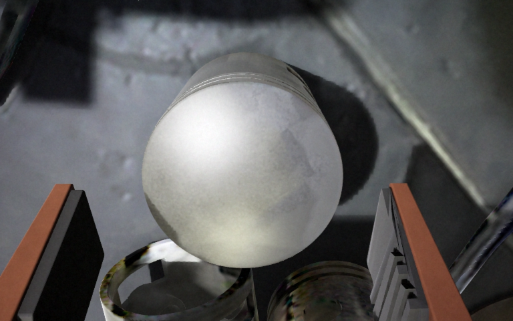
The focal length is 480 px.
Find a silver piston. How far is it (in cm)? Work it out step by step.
Pixel: (262, 200)
Opposite edges: (185, 250), (307, 86)
Size in pixels = √((307 − 185)² + (250 − 86)²) = 204 px
Actual size ≈ 6.1 cm
Distance from the camera = focal length × actual size / size in pixels = 480 × 6.1 / 204 = 14.4 cm
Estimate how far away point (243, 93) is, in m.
0.12
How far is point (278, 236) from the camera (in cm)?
13.7
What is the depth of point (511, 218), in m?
0.19
